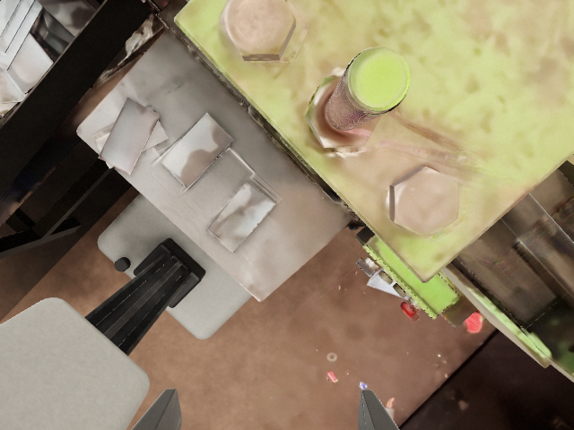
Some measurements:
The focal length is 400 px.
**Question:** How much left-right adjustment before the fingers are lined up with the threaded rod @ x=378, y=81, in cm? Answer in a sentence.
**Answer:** For the fingers to line up with the threaded rod @ x=378, y=81, the hand should shift 3 centimetres right.

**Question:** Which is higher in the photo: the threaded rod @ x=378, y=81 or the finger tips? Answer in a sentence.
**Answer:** The threaded rod @ x=378, y=81 is higher in the photo.

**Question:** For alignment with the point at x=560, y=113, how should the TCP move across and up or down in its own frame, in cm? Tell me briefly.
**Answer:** Shift 16 centimetres right and 4 centimetres up.

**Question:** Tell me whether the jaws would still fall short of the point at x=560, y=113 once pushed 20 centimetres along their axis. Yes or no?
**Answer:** No

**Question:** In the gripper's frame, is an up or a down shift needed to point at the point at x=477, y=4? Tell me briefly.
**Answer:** Move up.

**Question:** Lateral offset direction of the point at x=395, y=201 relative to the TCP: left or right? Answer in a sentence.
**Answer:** Relative to the end effector, the point at x=395, y=201 falls on the right.

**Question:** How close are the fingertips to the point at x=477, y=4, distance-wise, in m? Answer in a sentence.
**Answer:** From the end effector fingertips to the point at x=477, y=4 it is 0.23 metres.

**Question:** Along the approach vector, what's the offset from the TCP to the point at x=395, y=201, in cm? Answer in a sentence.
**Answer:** In the gripper's forward direction, the gap from the tips to the point at x=395, y=201 measures 12 centimetres.

